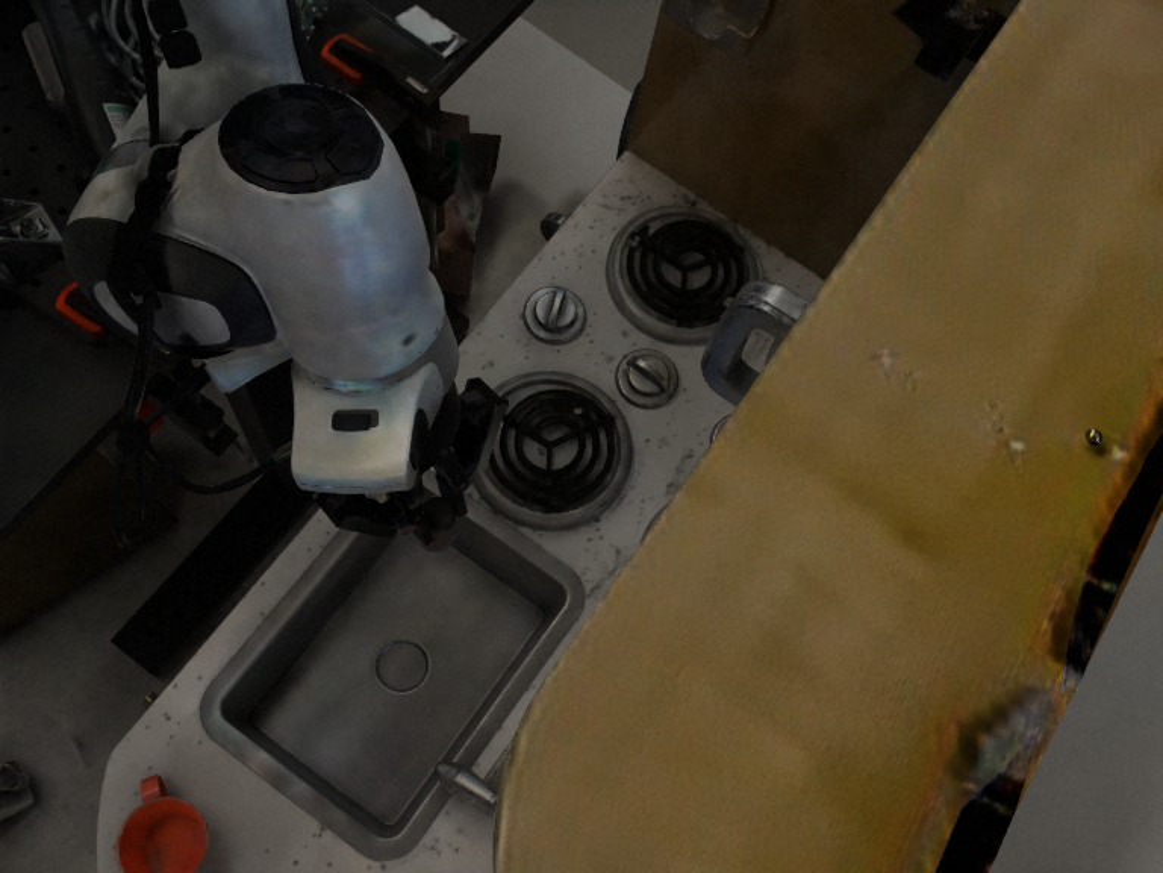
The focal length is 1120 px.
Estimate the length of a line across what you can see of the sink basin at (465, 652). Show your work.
Physical size ~ 25.3 cm
Edge pixels: (289, 798), (493, 512)
Apparent size = sqrt((493 - 289)**2 + (798 - 512)**2) = 351 px
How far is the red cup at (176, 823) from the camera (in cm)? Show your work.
Physical size ~ 5.4 cm
Edge pixels: (123, 823), (207, 823)
Apparent size = 207 - 123 = 84 px
Distance = focal length * physical size / apparent size = 1120 * 5.4 / 84 = 72.0 cm
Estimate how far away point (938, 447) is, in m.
0.48
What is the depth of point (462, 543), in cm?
92.1
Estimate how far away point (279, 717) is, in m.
0.87
